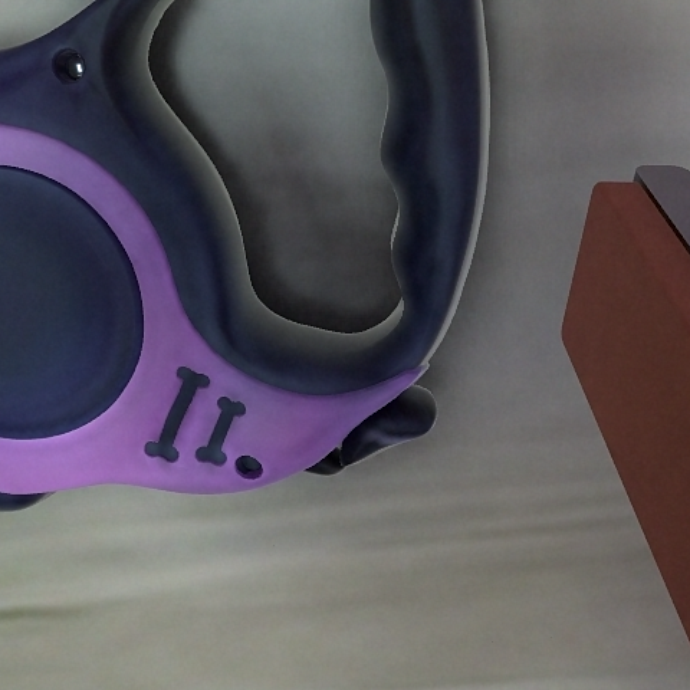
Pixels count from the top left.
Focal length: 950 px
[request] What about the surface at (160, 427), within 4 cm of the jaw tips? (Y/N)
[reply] N
